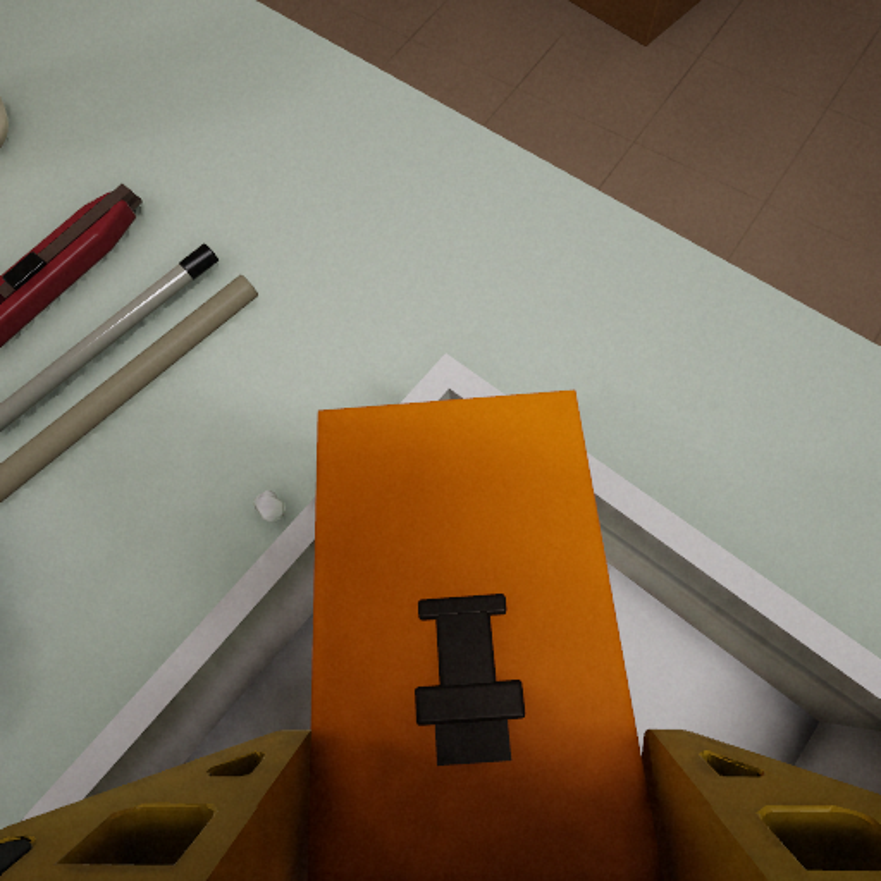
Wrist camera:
move needed by the fingertips to reach the red utility knife, gripper frame
Options: left 17.4 cm; down 6.2 cm; forward 19.8 cm | right 17.4 cm; down 6.2 cm; forward 19.8 cm | left 17.4 cm; up 6.2 cm; forward 19.8 cm | right 17.4 cm; up 6.2 cm; forward 19.8 cm
Answer: left 17.4 cm; up 6.2 cm; forward 19.8 cm
move needed by the fingertips to reach the beige-brown stick, gripper frame
Options: right 11.6 cm; down 2.8 cm; forward 17.2 cm | right 11.6 cm; up 2.8 cm; forward 17.2 cm | left 11.6 cm; down 2.8 cm; forward 17.2 cm | left 11.6 cm; up 2.8 cm; forward 17.2 cm
Answer: left 11.6 cm; up 2.8 cm; forward 17.2 cm
move needed by the fingertips to reach the light grey pen at (171, 279), gripper frame
Options: right 12.4 cm; up 5.1 cm; forward 19.1 cm | left 12.4 cm; down 5.1 cm; forward 19.1 cm | left 12.4 cm; up 5.1 cm; forward 19.1 cm | right 12.4 cm; down 5.1 cm; forward 19.1 cm
Answer: left 12.4 cm; up 5.1 cm; forward 19.1 cm
